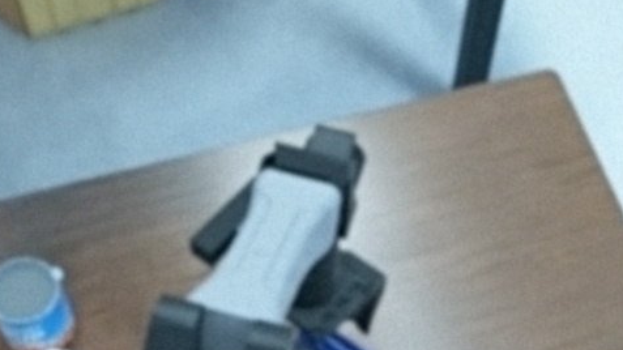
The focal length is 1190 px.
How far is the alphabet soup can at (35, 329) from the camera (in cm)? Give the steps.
Real size ≈ 6.4 cm
Edge pixels: (8, 341), (71, 315)
Size in pixels = √((71 − 8)² + (341 − 315)²) = 68 px
Depth = focal length × real size / size in pixels = 1190 × 6.4 / 68 = 112.0 cm
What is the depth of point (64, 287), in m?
1.21
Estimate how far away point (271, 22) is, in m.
2.32
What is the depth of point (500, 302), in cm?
124.6
